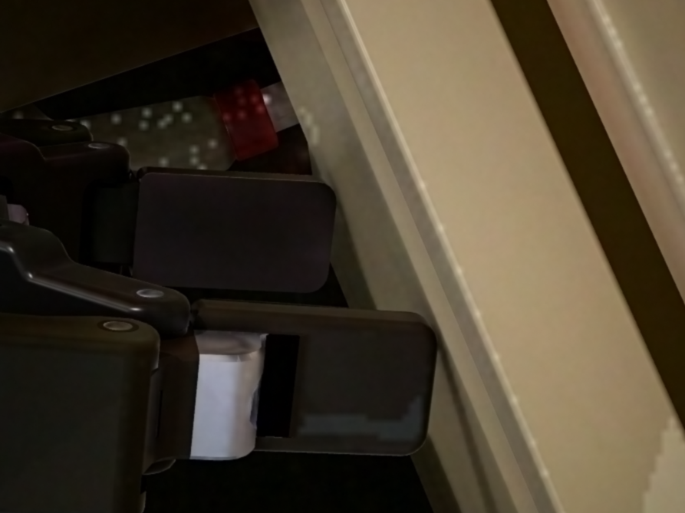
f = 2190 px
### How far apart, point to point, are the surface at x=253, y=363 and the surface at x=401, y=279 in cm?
4.9 cm

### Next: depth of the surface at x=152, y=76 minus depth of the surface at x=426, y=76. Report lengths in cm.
71.6 cm

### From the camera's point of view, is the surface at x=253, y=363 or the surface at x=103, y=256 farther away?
the surface at x=103, y=256

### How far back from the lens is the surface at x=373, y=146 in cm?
33.7 cm

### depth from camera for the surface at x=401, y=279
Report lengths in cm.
36.0 cm

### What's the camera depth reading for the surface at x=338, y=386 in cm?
33.3 cm

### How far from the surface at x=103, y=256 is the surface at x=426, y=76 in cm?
13.8 cm

